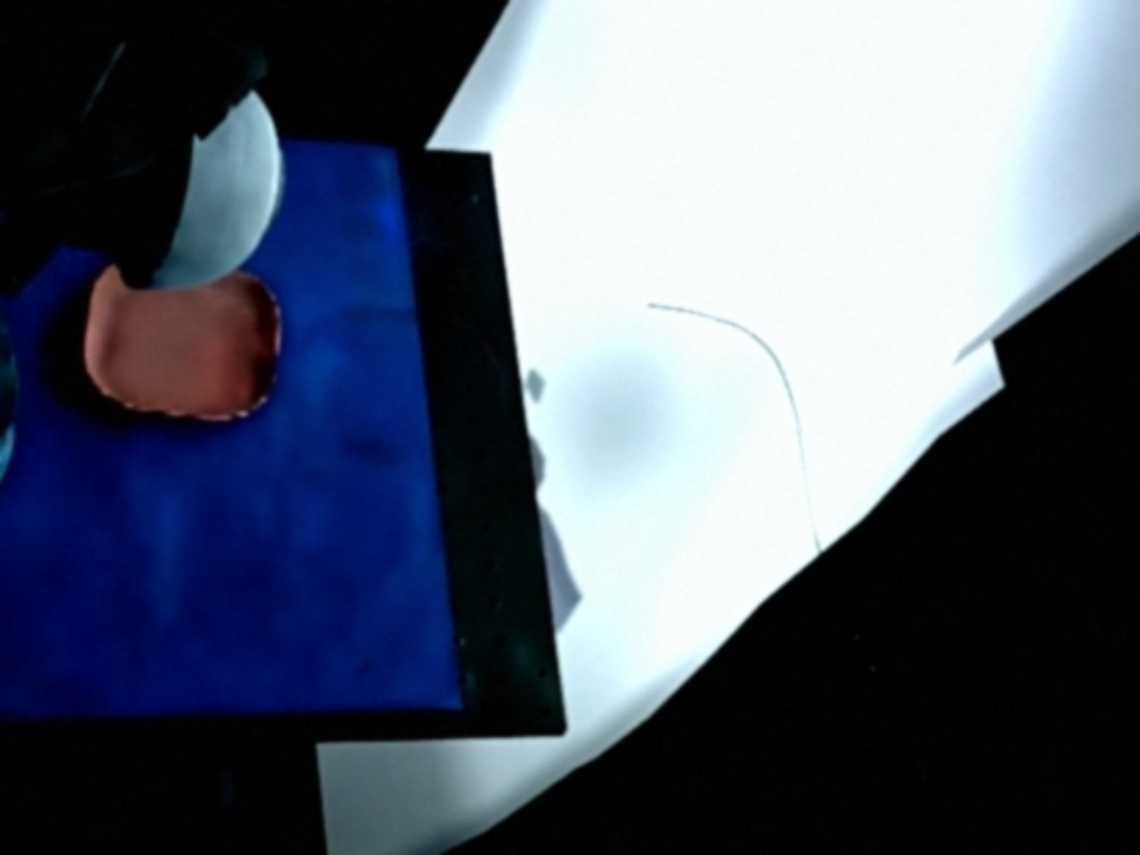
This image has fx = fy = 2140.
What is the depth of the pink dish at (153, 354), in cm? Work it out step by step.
Actual span ≈ 13.5 cm
Opposite edges: (84, 338), (278, 347)
Span in the image = √((278 - 84)² + (347 - 338)²) = 194 px
Depth = focal length · actual span / span in the image = 2140 · 13.5 / 194 = 148.9 cm
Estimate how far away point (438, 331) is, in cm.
159.9
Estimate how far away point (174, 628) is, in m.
1.43
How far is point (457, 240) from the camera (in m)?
1.64
